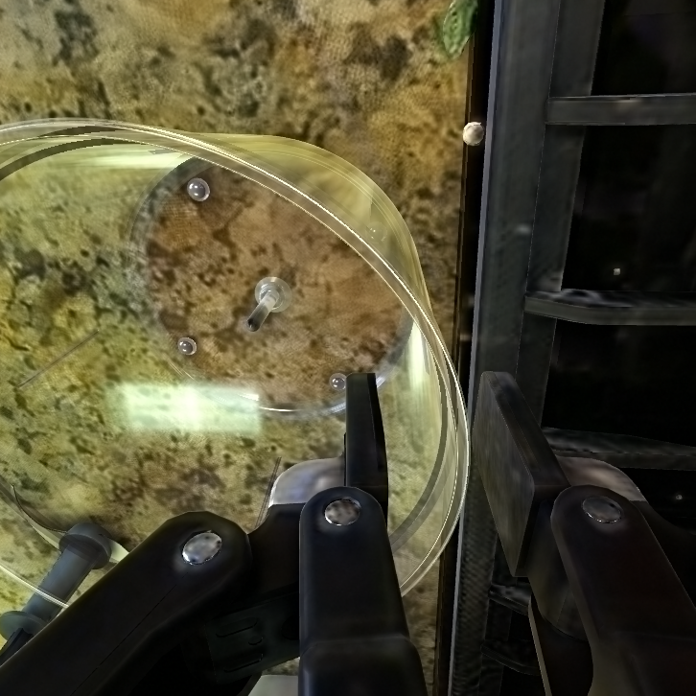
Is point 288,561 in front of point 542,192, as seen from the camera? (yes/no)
Yes.
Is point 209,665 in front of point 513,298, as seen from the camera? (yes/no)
Yes.
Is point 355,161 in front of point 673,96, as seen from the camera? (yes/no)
No.
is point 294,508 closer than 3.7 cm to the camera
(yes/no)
No.
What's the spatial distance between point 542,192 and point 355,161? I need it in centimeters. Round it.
Around 6 cm.
